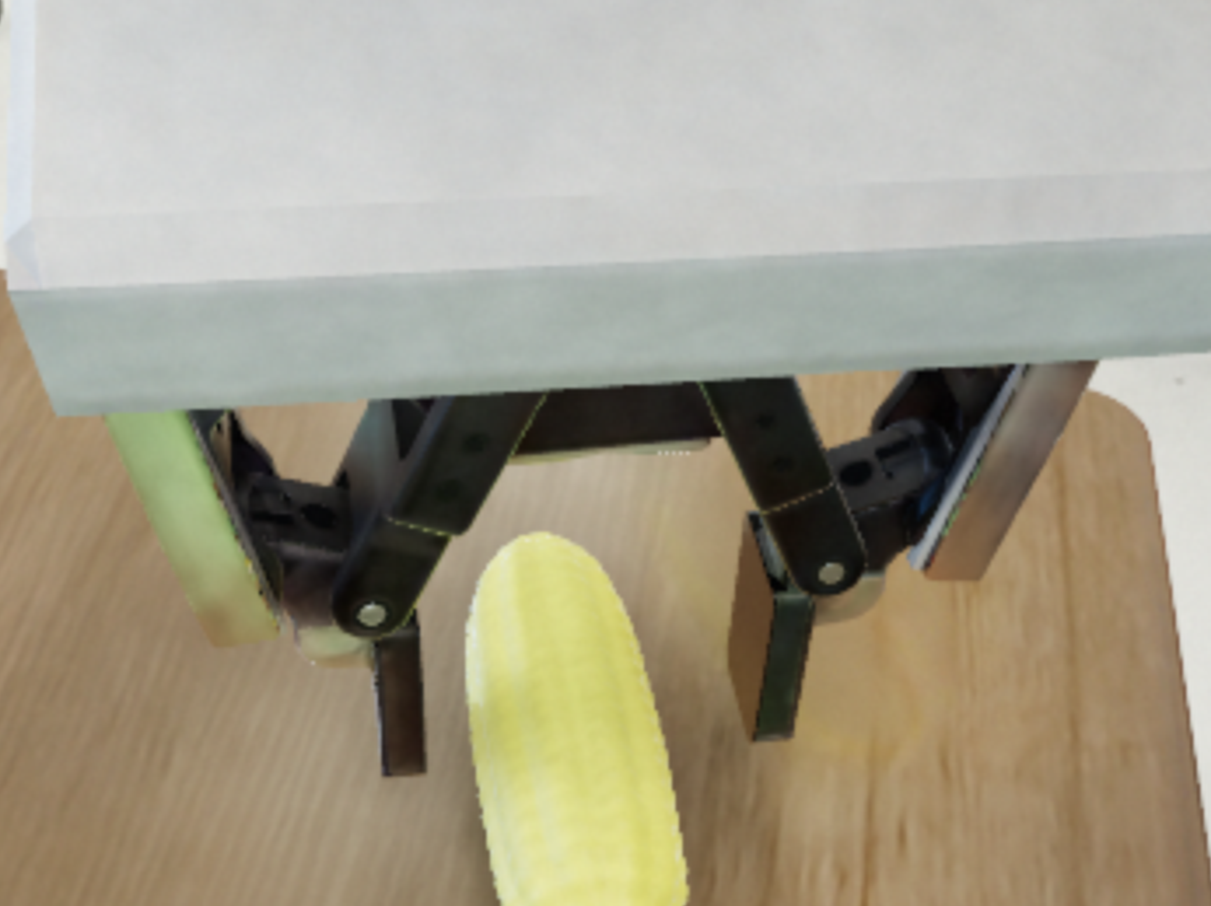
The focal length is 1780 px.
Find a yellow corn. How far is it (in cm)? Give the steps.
Pixel: (603, 767)
Opposite edges: (476, 772), (664, 741)
Span in the image = sqrt((664 - 476)^2 + (772 - 741)^2) = 191 px
Physical span ≈ 3.3 cm
Distance = focal length * physical span / span in the image = 1780 * 3.3 / 191 = 30.8 cm
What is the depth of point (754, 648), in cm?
29.9
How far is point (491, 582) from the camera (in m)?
0.327
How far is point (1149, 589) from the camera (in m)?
0.366
